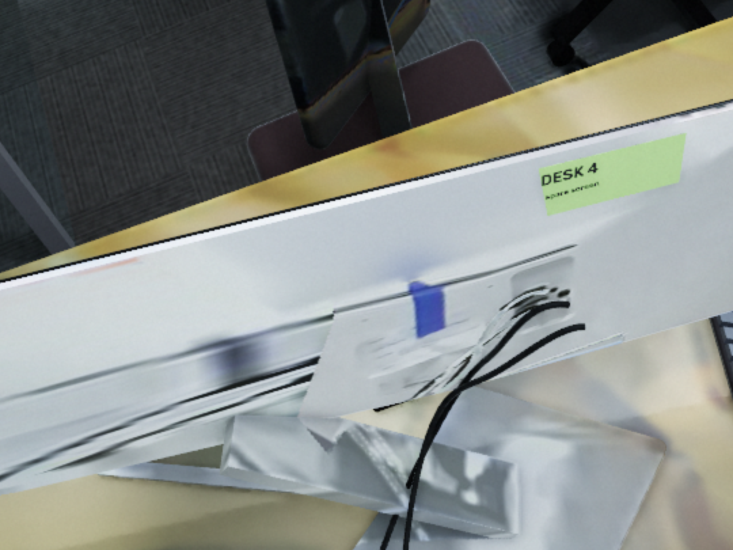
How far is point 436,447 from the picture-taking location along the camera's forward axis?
1195mm

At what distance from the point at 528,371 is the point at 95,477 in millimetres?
535

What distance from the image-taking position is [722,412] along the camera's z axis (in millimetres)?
1237

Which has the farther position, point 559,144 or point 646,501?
point 646,501

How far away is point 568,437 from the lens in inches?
49.12

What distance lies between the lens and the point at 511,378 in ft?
4.32

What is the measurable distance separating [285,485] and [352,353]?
170 millimetres

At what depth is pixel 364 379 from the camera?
42.70 inches

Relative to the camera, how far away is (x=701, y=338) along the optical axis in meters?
1.29

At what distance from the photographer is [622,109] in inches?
59.08

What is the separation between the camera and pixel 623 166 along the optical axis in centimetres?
87.4

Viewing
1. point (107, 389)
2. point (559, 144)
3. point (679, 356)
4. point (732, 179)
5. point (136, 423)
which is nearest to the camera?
point (559, 144)

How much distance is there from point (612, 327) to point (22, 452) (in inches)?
23.38

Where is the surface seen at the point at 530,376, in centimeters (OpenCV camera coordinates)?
(19.2, 11.9, 131.1)

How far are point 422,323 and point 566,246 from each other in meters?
0.15

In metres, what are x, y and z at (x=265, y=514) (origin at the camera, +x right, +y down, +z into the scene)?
(-0.115, 0.273, 1.287)

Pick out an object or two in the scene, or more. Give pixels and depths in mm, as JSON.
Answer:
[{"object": "monitor", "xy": [506, 522], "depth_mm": 1191}]

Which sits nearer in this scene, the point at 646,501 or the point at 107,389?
the point at 107,389
